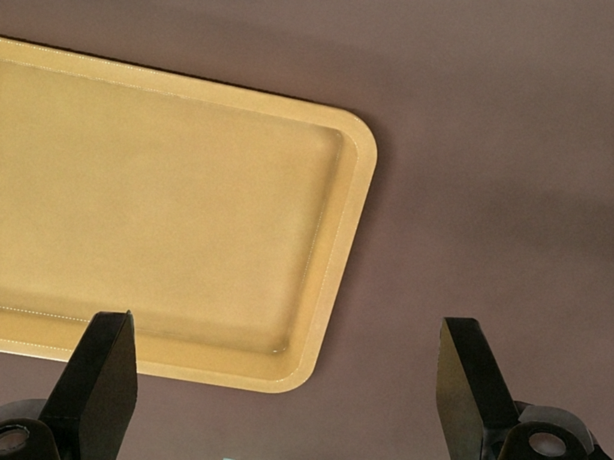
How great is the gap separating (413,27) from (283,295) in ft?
0.794

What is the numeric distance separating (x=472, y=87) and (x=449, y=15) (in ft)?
0.183

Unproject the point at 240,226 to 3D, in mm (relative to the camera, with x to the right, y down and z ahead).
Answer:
(-53, -3, 555)

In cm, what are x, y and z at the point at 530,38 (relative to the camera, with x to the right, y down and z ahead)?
(15.6, -13.4, 48.8)

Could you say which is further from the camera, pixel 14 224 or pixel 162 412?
pixel 162 412

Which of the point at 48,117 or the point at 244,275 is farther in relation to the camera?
the point at 244,275

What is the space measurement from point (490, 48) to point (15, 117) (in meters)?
0.344

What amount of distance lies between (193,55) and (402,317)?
0.283 m

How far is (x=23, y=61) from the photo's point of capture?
456 mm

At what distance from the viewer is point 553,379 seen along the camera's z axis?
2.125 feet

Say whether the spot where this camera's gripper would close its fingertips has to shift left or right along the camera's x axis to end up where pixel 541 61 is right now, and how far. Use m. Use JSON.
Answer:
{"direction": "right", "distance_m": 0.170}

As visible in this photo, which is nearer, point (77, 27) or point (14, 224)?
point (77, 27)

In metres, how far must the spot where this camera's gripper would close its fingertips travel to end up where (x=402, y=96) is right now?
0.382

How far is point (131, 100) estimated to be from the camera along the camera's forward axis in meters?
0.501

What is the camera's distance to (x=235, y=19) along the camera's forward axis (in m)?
0.477

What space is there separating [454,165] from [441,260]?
0.086 m

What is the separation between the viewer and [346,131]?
485mm

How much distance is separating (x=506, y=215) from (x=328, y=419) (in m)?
0.262

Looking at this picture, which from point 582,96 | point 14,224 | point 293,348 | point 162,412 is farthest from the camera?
point 162,412

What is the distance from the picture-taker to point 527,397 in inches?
25.92

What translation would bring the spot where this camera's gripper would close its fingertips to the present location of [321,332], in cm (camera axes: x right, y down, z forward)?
(1.5, 5.9, 42.1)

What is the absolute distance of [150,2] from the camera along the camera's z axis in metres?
0.470

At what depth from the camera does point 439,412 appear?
0.147 meters

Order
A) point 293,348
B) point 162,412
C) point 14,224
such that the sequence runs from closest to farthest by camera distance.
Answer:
point 14,224
point 293,348
point 162,412

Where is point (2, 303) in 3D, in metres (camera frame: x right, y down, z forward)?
(-0.256, 0.062, 0.588)

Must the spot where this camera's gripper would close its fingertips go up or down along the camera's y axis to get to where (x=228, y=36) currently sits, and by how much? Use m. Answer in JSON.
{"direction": "up", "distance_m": 0.159}

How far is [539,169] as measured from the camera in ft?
1.768
